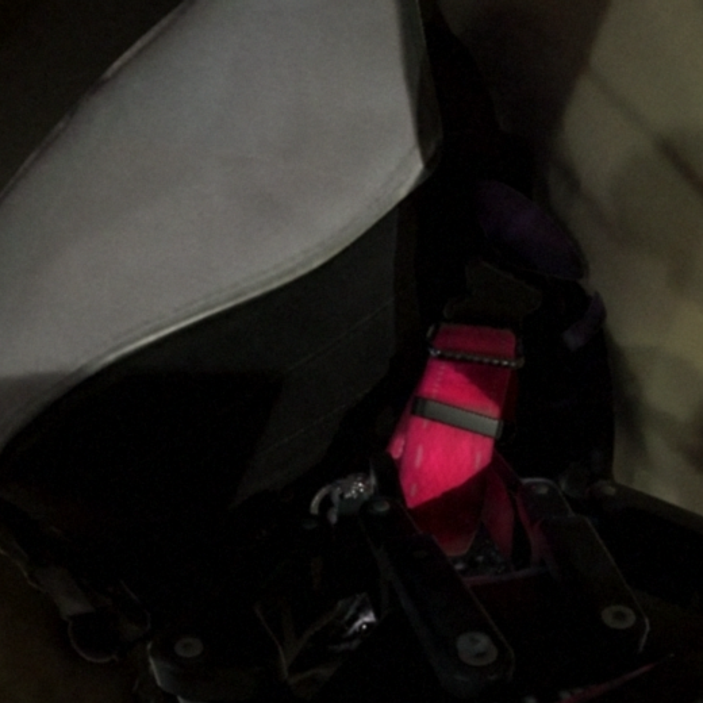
(1) Homework: given the wrist camera view, must the robot's hand move up or down to point directly at the purple band seen at <510, 219>?
Solution: Up
(2) From this vantage point, how far off is the purple band seen at <510, 219>?
Solution: 159 mm
(3) Does the TCP fall short of the point at <545, 176> after 30 mm along its heading? Reply YES or NO.
Solution: NO
(4) how much further forward from the fingertips to the point at <569, 204>
Solution: 11 mm
